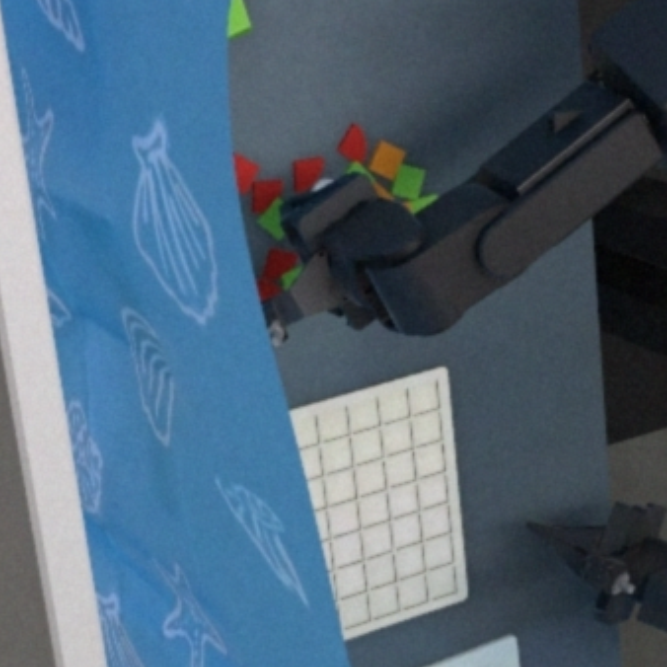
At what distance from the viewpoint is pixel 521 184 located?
1475mm

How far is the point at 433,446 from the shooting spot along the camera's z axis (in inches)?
72.10

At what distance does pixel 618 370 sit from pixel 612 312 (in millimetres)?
324

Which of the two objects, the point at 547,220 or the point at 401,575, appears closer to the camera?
the point at 547,220

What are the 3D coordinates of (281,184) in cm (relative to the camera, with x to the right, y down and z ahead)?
(-4.1, -11.7, 170.0)

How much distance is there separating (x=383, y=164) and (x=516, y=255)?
0.938 ft

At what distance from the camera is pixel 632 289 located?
2.207 meters

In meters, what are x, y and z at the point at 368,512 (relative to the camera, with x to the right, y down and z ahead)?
(0.029, 0.151, 1.816)

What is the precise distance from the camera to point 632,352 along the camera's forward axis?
2539 mm

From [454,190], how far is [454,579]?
0.477 meters

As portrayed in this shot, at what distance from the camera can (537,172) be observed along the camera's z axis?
1.476 metres

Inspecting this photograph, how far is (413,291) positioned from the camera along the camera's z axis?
147.4cm

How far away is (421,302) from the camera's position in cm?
147.9

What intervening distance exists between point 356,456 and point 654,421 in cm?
86.3

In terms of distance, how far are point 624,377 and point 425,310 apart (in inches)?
43.27

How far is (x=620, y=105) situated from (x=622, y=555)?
0.425 metres

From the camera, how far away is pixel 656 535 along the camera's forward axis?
1818mm

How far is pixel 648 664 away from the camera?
3002 millimetres

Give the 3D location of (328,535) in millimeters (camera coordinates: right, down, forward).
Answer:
(-4, 170, 1803)
